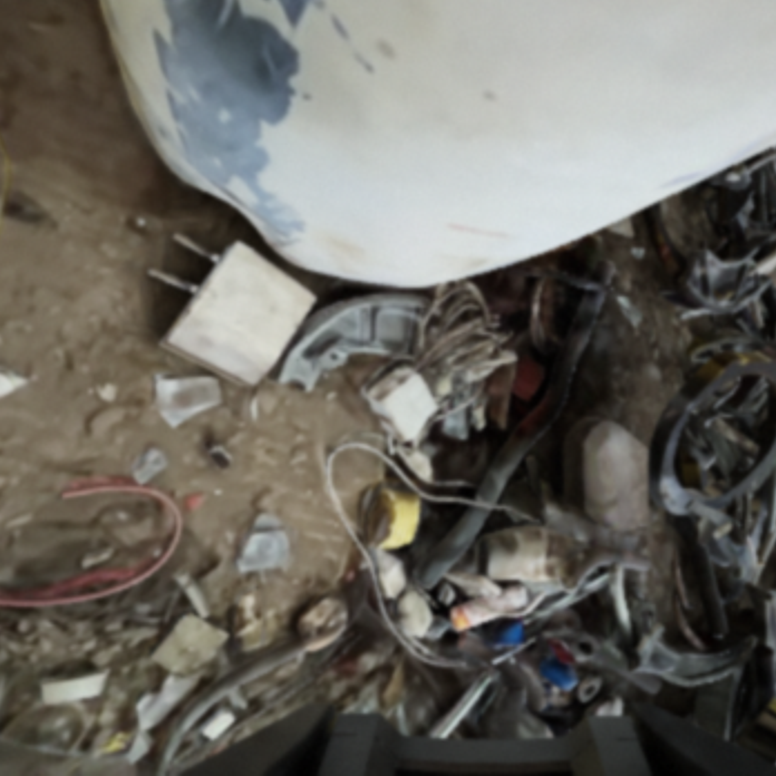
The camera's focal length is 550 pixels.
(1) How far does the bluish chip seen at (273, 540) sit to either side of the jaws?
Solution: Left 11.1 cm.
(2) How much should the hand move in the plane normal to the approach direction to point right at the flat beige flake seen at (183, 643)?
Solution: Left 15.1 cm; down 10.5 cm.
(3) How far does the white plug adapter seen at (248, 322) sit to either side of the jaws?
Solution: Left 11.2 cm.
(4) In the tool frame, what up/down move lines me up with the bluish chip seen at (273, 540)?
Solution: Down 5.9 cm.
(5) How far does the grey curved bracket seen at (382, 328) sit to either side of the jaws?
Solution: Left 5.0 cm.
